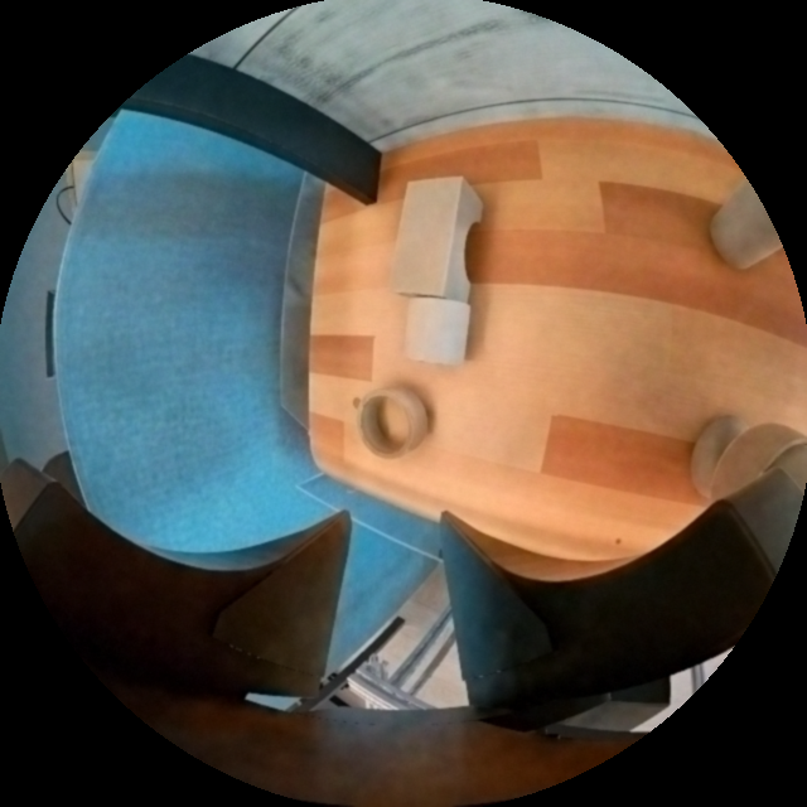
> I need the actual distance from the short cylinder near 447,334 to the hollow ring near 418,436, not the on-screen one.
around 0.059 metres
> Need the farther of the hollow ring near 418,436 and the short cylinder near 447,334 from the camera.
the hollow ring
> Would you say the short cylinder near 447,334 is wider than 0.061 metres?
no
